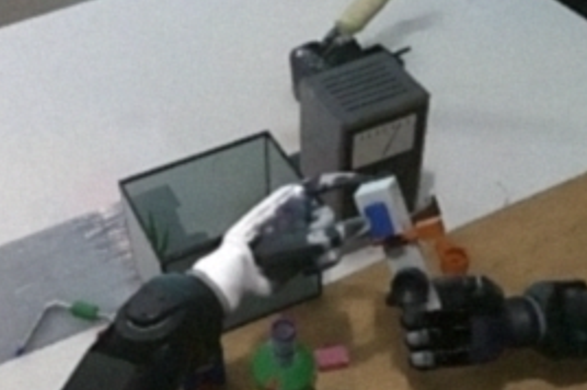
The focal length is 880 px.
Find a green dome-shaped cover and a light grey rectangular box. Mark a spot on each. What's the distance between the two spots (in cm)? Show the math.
Green dome-shaped cover: pixel (292, 382), depth ~ 84.2 cm
Light grey rectangular box: pixel (388, 202), depth ~ 76.9 cm
Gap across the image ~ 19.0 cm
Depth gap = 84.2 - 76.9 = 7.3 cm
Distance = sqrt(gap across the image**2 + depth gap**2) = sqrt(19.0**2 + 7.3**2) = 20.4 cm
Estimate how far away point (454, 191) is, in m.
1.20
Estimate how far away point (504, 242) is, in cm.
112.2
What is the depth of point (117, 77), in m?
1.45
